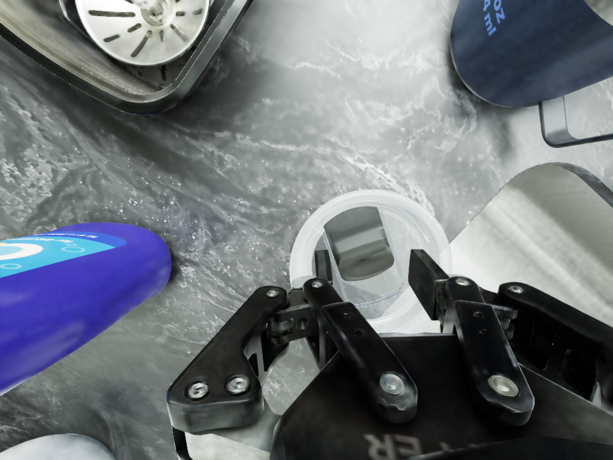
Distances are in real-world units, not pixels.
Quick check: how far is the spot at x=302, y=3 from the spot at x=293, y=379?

0.267 m.

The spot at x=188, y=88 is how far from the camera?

0.156 m.

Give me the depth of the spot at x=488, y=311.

0.096 m.

